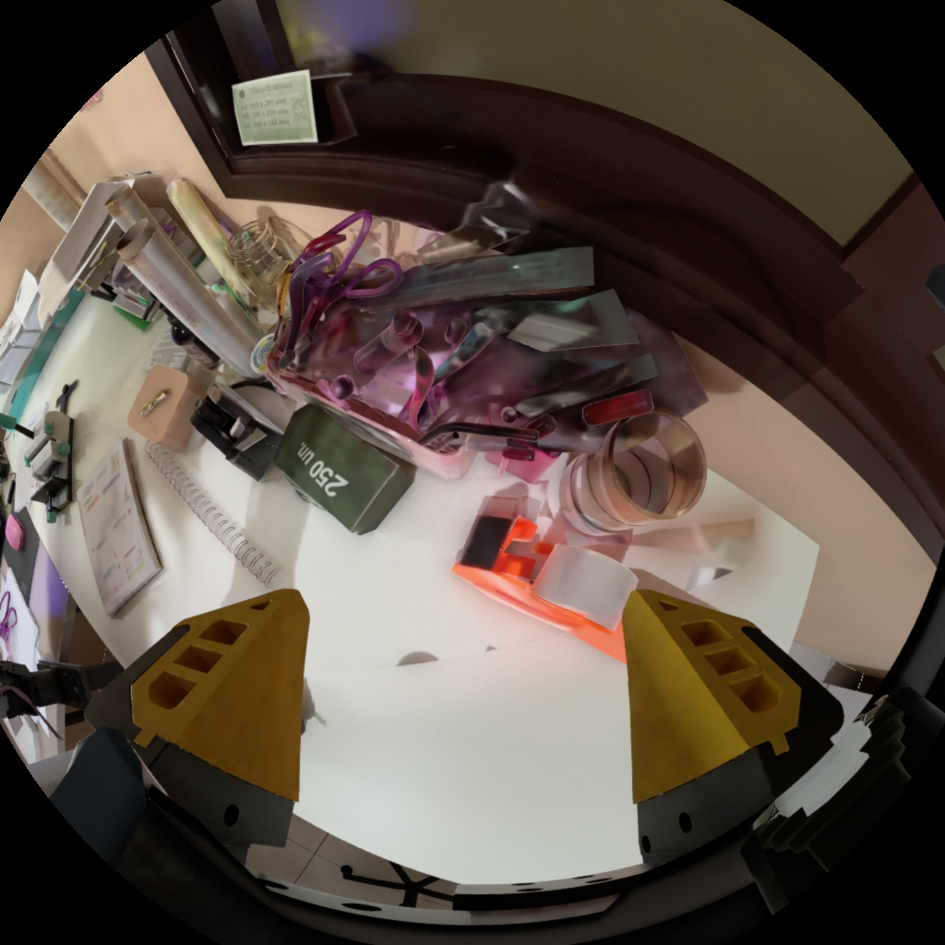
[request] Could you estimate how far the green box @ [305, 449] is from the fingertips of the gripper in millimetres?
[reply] 263 mm
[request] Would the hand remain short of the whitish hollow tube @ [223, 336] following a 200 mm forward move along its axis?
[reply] yes
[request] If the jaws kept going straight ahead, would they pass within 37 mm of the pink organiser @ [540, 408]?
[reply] no
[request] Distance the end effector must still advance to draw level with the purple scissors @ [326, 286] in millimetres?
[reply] 241 mm
